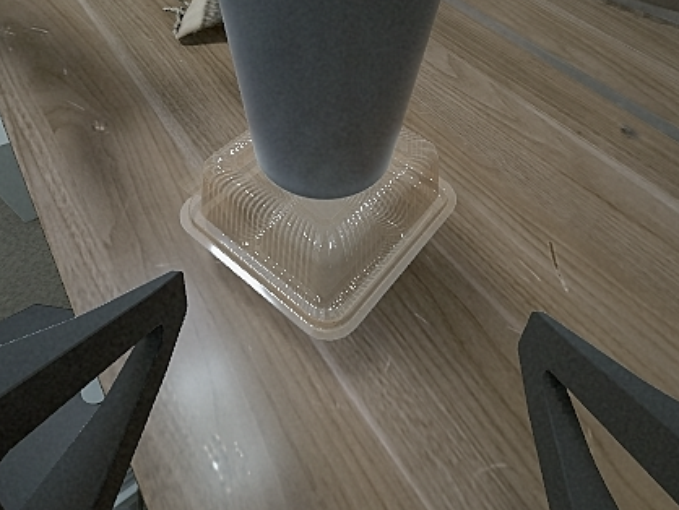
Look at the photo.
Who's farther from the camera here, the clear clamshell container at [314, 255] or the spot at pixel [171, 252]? The farther one is the spot at pixel [171, 252].
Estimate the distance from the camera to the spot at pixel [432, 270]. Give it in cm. 28.3 cm, roughly.
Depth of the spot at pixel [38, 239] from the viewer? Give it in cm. Estimated at 126.2 cm.
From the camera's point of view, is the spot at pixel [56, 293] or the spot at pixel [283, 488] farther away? I'd go with the spot at pixel [56, 293].
